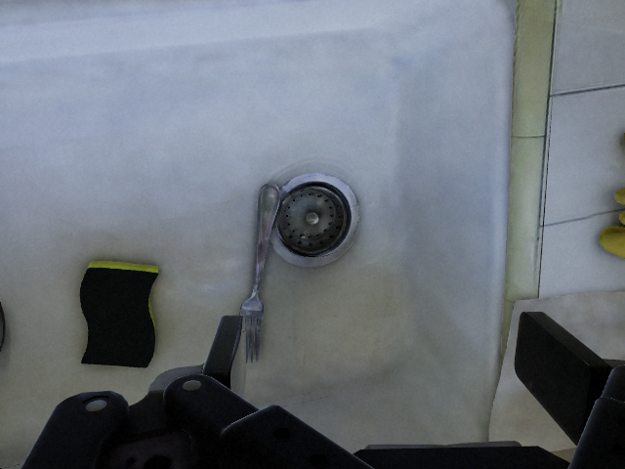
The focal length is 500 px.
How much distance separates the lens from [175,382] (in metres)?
0.107

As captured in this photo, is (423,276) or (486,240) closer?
(486,240)

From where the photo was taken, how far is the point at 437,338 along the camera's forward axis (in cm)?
58.8

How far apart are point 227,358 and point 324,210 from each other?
1.570 feet

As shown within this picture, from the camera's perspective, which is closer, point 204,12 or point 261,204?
point 204,12

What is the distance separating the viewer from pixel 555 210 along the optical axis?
1.395ft

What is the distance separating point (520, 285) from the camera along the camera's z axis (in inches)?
17.77

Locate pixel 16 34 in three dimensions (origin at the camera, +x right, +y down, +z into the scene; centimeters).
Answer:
(-20.5, -13.8, 34.5)

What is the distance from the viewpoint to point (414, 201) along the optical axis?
22.56 inches

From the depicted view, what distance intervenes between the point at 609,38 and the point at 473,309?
0.264 meters

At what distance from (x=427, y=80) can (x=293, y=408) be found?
394mm

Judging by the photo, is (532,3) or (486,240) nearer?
(532,3)

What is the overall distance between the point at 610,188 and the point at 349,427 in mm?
363

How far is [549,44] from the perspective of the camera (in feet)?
1.232

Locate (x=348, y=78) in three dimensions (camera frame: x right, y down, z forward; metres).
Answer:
(0.038, -0.166, 0.534)

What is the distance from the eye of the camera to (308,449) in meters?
0.080

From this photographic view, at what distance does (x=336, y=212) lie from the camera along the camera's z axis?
0.598 metres
